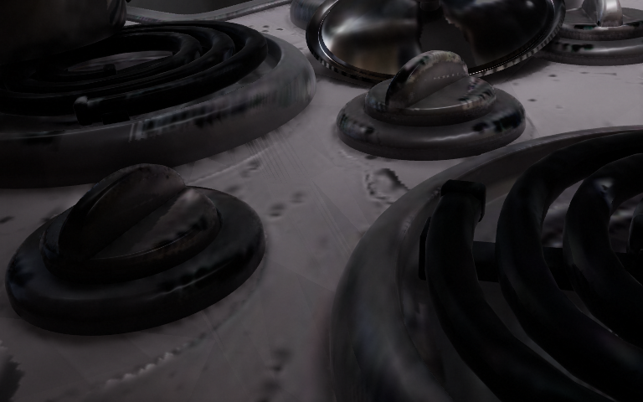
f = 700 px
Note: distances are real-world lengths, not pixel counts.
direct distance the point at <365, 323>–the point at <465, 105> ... 93 mm
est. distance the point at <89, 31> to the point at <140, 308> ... 135 mm
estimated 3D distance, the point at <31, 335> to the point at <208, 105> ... 87 mm
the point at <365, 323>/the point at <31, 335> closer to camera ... the point at <365, 323>
